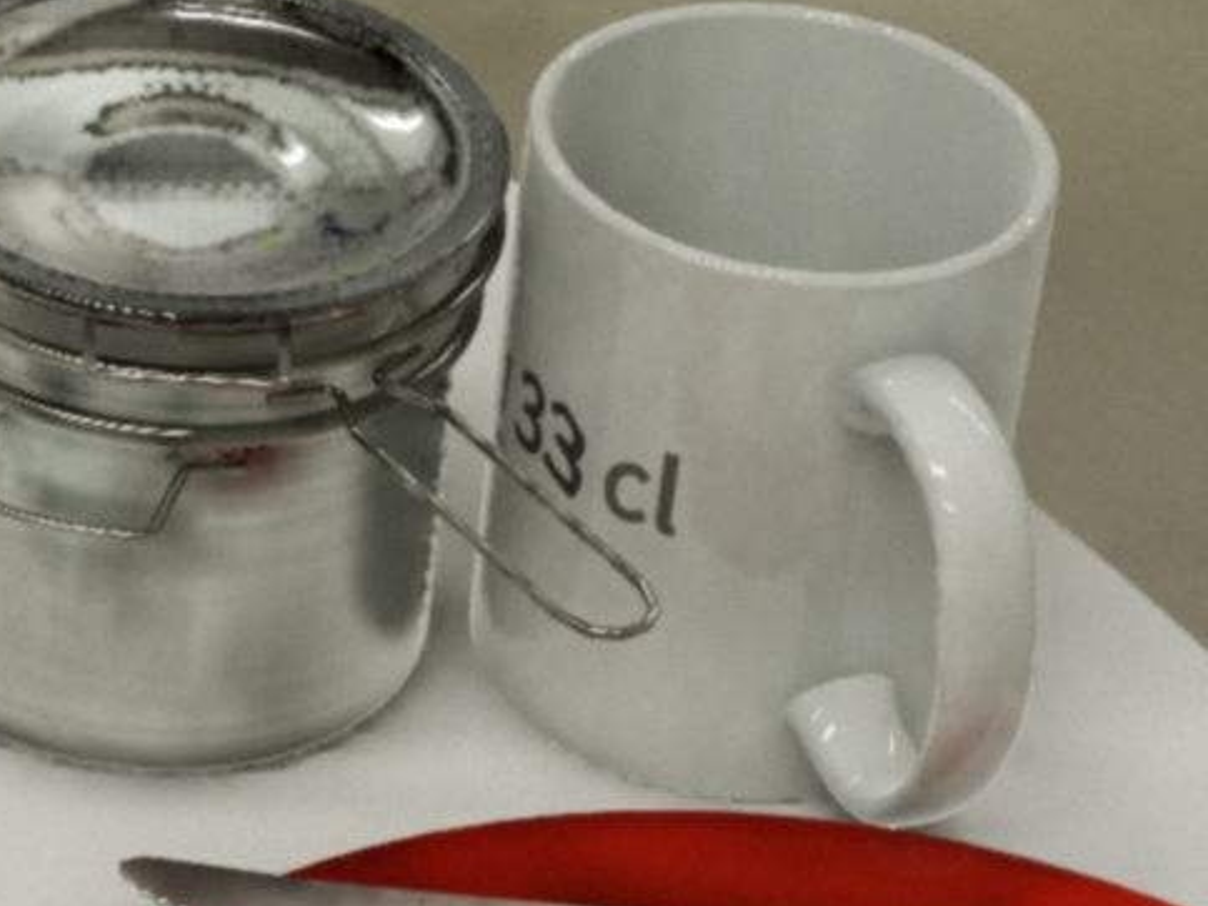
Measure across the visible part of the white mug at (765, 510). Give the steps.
Actual span: about 12.4 cm
Edge pixels: (734, 798), (820, 10)
Span in the image = sqrt((820 - 734)^2 + (798 - 10)^2) = 793 px
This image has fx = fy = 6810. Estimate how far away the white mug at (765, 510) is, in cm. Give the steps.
Distance = focal length * actual span / span in the image = 6810 * 12.4 / 793 = 106.5 cm
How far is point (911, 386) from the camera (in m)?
1.008
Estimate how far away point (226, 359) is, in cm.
101.7
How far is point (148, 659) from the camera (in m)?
1.036
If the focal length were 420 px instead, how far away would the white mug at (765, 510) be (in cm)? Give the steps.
Distance = focal length * actual span / span in the image = 420 * 12.4 / 793 = 6.6 cm
